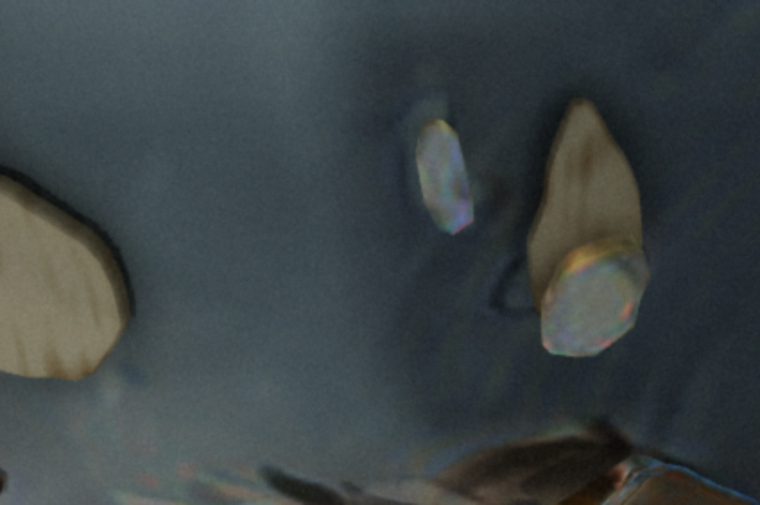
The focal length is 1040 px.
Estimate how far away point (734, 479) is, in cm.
18.8
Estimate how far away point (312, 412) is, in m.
0.171
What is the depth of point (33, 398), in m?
0.165
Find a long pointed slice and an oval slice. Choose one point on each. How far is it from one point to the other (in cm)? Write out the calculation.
Long pointed slice: pixel (583, 153), depth ≈ 13.8 cm
Oval slice: pixel (11, 253), depth ≈ 14.3 cm
Offset in the image plane ≈ 8.0 cm
Depth offset = 14.3 − 13.8 = 0.5 cm
Distance = √(offset in the image plane² + depth offset²) = √(8.0² + 0.5²) = 8.0 cm
